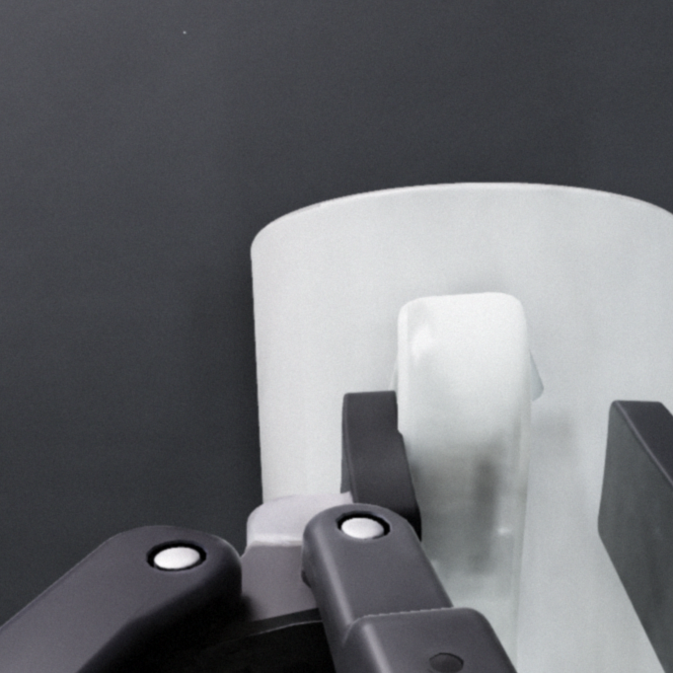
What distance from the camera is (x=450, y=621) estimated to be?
0.100m

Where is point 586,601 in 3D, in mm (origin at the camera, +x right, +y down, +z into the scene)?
(39, 41, 187)

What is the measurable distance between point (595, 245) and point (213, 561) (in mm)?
103

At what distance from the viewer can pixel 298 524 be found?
0.442 feet

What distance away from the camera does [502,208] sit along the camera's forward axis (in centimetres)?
19.2

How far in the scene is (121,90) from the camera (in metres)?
0.284

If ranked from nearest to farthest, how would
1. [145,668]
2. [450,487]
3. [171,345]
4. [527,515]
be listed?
[145,668], [450,487], [527,515], [171,345]

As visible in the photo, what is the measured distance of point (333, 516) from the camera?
0.409 ft

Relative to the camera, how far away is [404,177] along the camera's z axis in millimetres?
283

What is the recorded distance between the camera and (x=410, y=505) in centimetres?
13.4

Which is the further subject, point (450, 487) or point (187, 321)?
point (187, 321)

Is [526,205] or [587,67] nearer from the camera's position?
[526,205]

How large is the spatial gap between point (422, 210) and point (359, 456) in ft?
0.195

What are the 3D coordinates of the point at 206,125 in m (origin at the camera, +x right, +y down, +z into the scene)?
(-0.030, -0.050, 0.283)

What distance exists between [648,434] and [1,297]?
0.539ft

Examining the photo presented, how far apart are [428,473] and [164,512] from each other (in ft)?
0.405

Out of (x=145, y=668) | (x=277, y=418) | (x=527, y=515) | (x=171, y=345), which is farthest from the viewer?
(x=171, y=345)

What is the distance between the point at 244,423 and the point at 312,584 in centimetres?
14.9

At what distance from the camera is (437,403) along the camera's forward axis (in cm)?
15.1

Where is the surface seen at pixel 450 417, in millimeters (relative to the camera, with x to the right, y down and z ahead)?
(14, 10, 150)

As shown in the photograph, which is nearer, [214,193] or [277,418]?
[277,418]

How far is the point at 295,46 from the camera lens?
28.9cm

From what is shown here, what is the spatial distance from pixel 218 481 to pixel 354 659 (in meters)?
0.167
